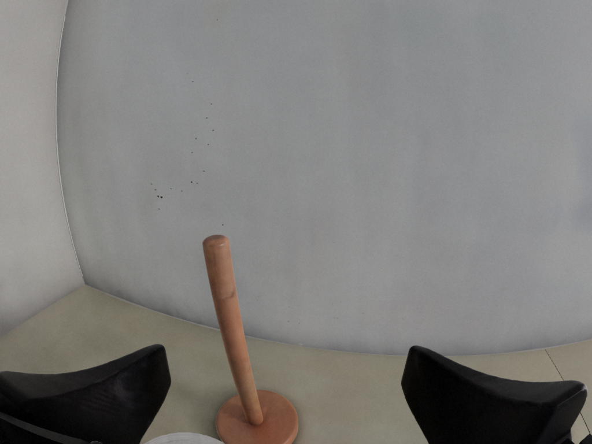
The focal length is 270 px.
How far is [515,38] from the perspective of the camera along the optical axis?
0.822 ft

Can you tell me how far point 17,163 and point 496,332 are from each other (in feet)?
4.276

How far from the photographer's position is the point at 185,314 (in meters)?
0.601

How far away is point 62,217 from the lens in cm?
66.3

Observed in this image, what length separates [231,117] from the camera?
1.401 feet

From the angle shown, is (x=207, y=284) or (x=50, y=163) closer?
(x=207, y=284)

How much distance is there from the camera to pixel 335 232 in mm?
433

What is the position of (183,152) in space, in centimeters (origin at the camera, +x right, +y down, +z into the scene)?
(-21.8, -13.4, 47.3)

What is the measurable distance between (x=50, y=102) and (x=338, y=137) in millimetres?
929

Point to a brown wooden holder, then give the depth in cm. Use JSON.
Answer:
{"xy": [255, 419], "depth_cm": 31.0}

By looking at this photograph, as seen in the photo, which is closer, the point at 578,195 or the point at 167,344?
the point at 578,195

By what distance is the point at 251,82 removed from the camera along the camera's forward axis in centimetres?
40.0

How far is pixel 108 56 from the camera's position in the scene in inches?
18.31

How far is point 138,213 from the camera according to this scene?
55.4 cm

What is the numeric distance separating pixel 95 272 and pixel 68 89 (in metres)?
0.598

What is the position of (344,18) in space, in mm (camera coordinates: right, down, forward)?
(76, -320, 328)

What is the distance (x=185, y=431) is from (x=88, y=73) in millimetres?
867

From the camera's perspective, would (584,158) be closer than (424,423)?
No
